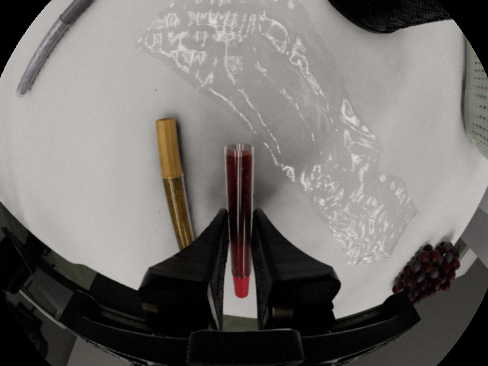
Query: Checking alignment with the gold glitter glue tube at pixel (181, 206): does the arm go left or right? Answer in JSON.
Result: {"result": "left"}
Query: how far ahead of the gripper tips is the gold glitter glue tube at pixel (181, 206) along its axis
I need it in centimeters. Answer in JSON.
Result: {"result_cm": 0.6}
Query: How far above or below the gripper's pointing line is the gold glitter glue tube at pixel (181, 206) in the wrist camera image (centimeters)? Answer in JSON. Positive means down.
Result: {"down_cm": -0.6}
